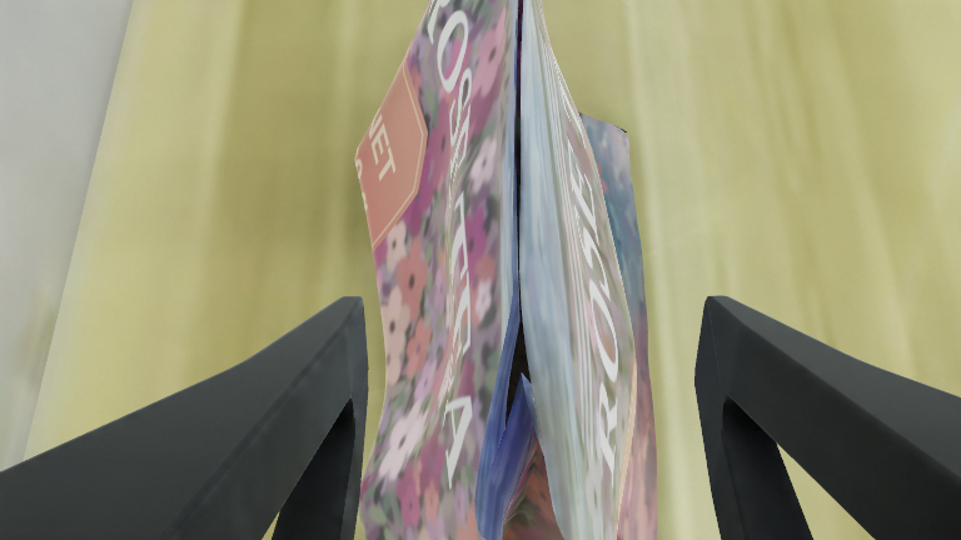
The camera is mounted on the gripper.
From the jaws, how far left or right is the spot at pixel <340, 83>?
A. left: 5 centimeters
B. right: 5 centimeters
A
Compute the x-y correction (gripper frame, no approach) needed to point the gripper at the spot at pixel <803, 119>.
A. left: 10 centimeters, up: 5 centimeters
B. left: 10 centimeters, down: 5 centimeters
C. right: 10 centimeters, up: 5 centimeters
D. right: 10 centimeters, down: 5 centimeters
D
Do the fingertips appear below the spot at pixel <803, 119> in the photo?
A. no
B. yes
B
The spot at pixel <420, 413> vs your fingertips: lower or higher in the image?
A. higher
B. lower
B
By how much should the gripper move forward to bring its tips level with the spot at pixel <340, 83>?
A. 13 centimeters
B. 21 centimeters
B
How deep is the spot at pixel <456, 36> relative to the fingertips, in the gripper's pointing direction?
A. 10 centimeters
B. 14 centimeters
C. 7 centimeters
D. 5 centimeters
A
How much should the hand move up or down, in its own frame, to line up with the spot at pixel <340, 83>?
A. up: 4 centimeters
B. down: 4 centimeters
B
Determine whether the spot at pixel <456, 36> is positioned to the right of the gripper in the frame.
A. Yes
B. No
B
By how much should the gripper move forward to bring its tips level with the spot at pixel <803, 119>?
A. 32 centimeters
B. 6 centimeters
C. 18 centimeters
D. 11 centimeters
C
